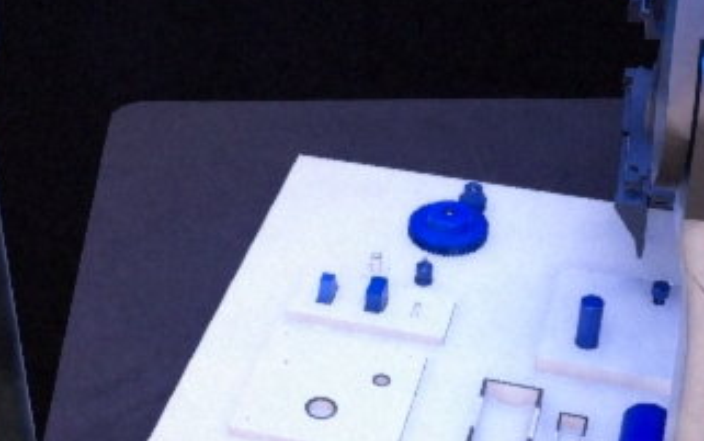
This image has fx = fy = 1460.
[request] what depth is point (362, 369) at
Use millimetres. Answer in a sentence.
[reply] Measured from the camera, point (362, 369) is 999 millimeters away.
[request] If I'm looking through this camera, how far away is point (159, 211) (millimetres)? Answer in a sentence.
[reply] The camera's distance to point (159, 211) comes out to 1173 millimeters.
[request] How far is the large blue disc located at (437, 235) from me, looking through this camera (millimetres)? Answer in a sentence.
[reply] The large blue disc located at (437, 235) lies at roughly 1123 millimeters from the camera.
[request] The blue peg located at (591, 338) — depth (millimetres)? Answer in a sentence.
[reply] The camera sees the blue peg located at (591, 338) at a depth of 1008 millimeters.
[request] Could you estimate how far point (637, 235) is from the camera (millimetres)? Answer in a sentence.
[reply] Seen from the camera, point (637, 235) lies at a depth of 1005 millimeters.
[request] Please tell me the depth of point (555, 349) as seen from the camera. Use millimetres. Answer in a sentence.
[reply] The camera depth at point (555, 349) is 1012 millimeters.
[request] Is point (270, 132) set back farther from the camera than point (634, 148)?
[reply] Yes.
